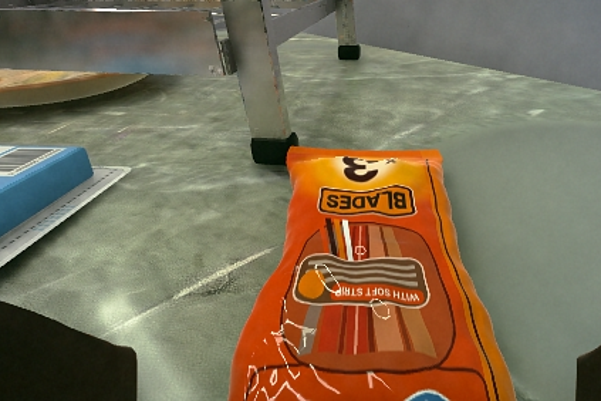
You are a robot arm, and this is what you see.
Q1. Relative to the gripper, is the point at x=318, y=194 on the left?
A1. yes

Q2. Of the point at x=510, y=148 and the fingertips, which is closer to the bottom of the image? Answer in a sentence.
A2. The fingertips are closer to the bottom edge than the point at x=510, y=148.

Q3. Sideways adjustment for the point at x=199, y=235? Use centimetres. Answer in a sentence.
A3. Taken left-right from the claw, the point at x=199, y=235 is located 6.2 cm to the left.

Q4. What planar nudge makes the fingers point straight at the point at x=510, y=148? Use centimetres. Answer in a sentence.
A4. In the plane normal to the approach direction, the tool must move to align with the point at x=510, y=148 by 9.1 cm to the right and 2.3 cm up.

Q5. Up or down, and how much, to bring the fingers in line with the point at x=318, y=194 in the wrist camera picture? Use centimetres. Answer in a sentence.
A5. Seen from the wrist camera, the point at x=318, y=194 sits off the gripper axis vertically, at 1.4 cm up.

